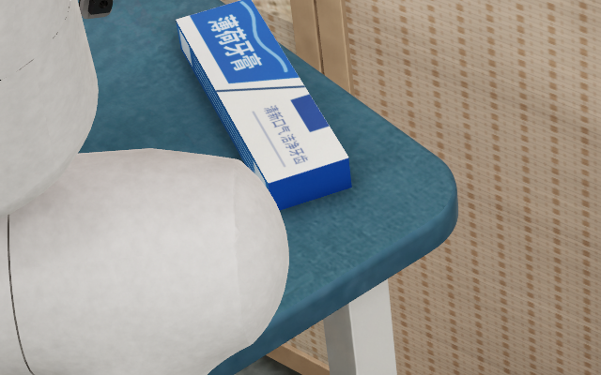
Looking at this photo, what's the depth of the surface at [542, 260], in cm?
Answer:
205 cm
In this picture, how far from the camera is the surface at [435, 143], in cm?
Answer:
205 cm
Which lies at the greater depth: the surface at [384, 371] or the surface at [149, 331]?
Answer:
the surface at [384, 371]
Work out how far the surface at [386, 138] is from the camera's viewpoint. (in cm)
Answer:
167 cm
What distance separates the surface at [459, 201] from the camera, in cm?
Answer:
208 cm
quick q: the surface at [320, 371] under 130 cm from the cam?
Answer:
no
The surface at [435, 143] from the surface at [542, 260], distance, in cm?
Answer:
15 cm
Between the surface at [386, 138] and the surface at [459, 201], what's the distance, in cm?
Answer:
42 cm
